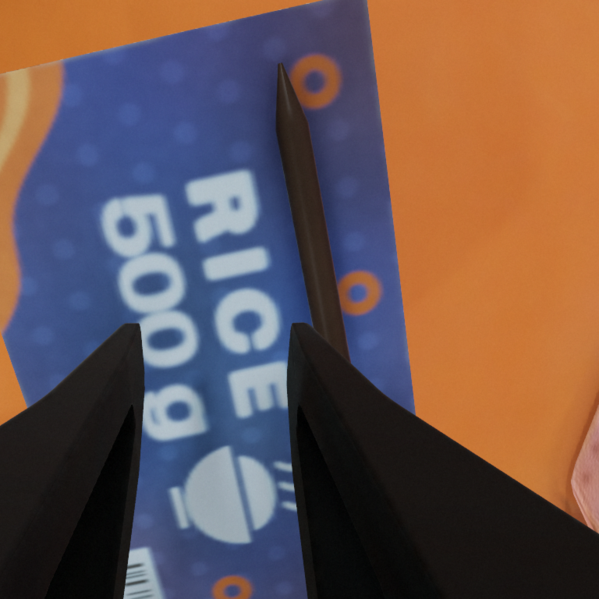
Input: Compared with the jaws, is point (31, 157) on the left or the right?
Output: left
Input: What is the remaining forward travel for the fingers to reach the black pen at pixel (328, 317), in centimetres? A rough figure will do. Spell it out.
Output: four centimetres
Input: Distance from the jaw tips to point (412, 399) along the approach axis, in centimetres? A rough figure will do. Spell it out.
Output: four centimetres
Input: How far ahead along the tool axis is point (31, 157) from the TCP, in centimetres? A rough figure will do. Spell it out.
Output: six centimetres
Input: Point (126, 115) within 4 centimetres of the fingers' ends? Write 1 for yes and 0 for no.
Output: 0
Input: Does the black pen at pixel (328, 317) lie on the left-hand or right-hand side of the gripper?
Output: right
